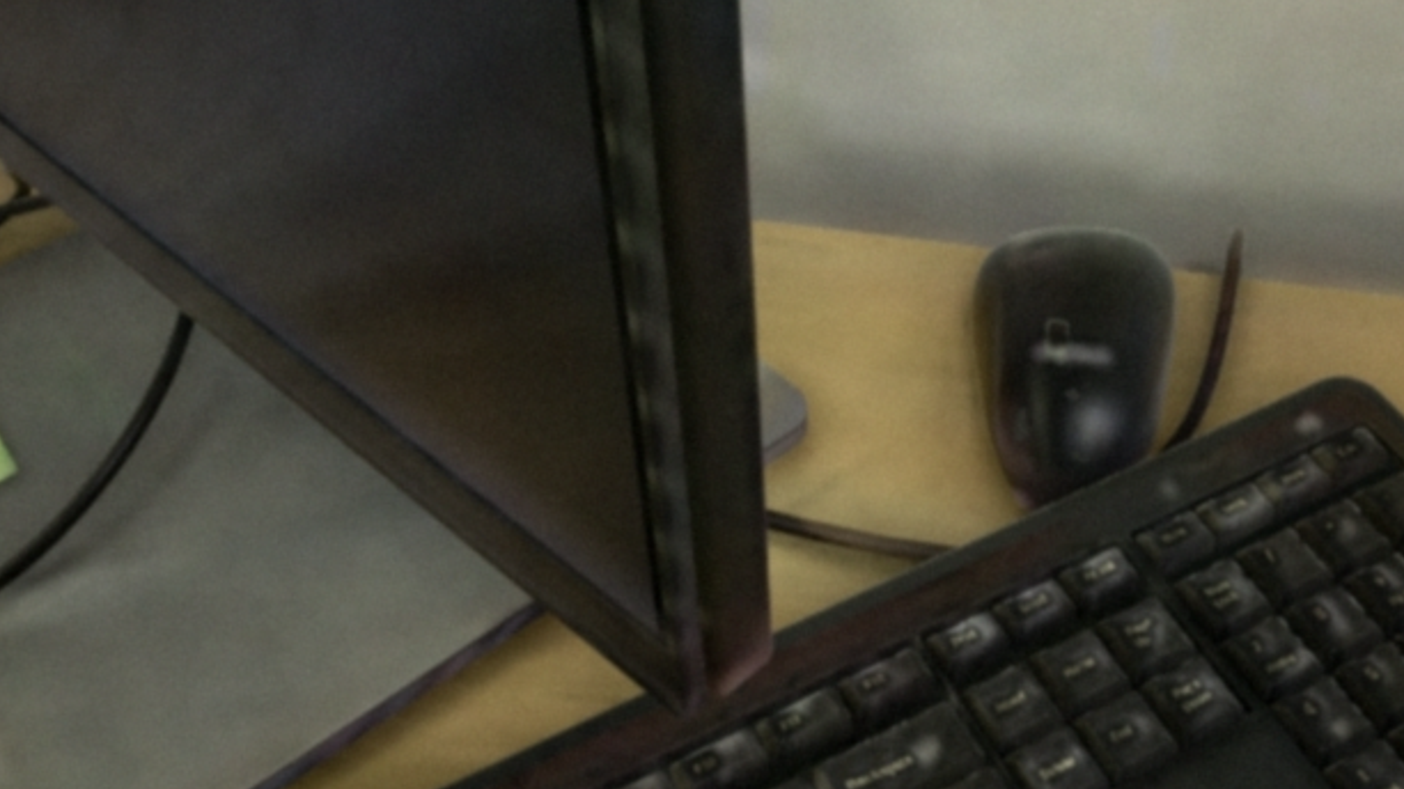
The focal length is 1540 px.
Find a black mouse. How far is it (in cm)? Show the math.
Position in the image: (1088, 349)
Opposite edges: (975, 370), (1169, 370)
Apparent size = 1169 - 975 = 194 px
Real size ~ 5.6 cm
Depth = focal length * real size / apparent size = 1540 * 5.6 / 194 = 44.5 cm
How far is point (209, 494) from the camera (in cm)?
43.6
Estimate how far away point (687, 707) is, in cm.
18.6
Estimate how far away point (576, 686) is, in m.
0.397
